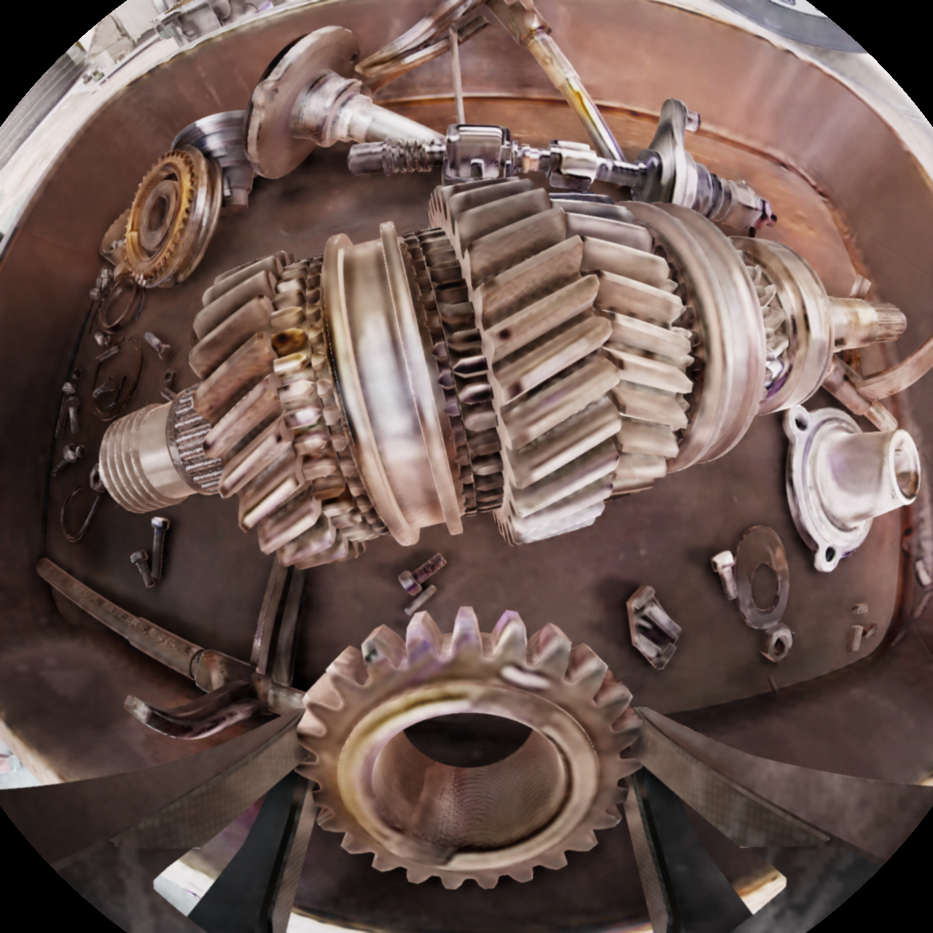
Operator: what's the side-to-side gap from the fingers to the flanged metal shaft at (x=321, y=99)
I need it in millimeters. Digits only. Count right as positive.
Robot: -76
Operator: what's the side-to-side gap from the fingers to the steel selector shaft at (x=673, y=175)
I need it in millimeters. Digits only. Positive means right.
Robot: 97
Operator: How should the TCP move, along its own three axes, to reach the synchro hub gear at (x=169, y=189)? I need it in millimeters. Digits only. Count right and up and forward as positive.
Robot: (-174, 212, 99)
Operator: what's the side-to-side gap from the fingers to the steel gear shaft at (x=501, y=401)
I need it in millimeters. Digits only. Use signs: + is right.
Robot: 6
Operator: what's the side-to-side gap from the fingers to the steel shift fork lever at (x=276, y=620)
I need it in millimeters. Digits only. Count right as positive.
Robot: -78
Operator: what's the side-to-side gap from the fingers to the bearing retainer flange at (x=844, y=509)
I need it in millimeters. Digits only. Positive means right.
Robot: 175
